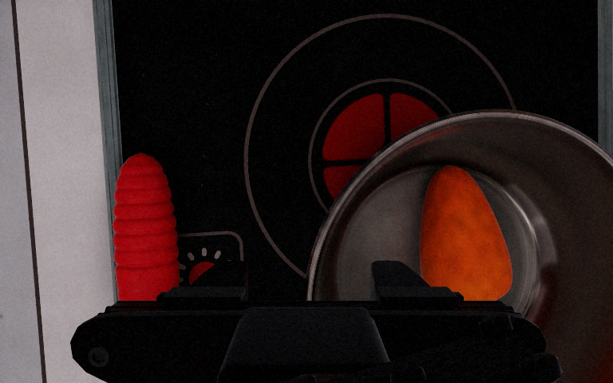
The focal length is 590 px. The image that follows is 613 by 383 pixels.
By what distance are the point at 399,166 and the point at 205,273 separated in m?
0.09

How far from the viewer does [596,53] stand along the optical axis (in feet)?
0.77

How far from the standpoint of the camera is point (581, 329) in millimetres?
215

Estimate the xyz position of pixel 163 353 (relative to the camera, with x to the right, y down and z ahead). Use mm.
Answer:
(-29, 33, 120)

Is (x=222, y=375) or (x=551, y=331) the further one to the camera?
(x=551, y=331)

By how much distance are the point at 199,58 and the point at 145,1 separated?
0.090 feet

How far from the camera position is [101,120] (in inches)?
8.45

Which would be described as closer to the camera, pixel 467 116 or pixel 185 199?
pixel 467 116

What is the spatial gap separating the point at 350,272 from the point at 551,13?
0.423ft

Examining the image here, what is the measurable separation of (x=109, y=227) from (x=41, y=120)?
4.6 centimetres

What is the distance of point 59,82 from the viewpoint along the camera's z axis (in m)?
0.21

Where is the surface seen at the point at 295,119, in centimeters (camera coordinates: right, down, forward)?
(-0.4, -2.7, 22.1)

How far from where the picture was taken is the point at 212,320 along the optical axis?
0.393 ft

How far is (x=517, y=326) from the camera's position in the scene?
4.72 inches

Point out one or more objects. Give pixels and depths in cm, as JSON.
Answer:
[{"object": "spoon", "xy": [141, 187], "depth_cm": 20.1}, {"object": "orange toy food", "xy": [466, 265], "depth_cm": 19.9}]

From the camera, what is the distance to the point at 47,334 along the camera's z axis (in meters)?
0.22

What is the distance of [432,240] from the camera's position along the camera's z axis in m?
0.21

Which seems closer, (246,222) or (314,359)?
(314,359)
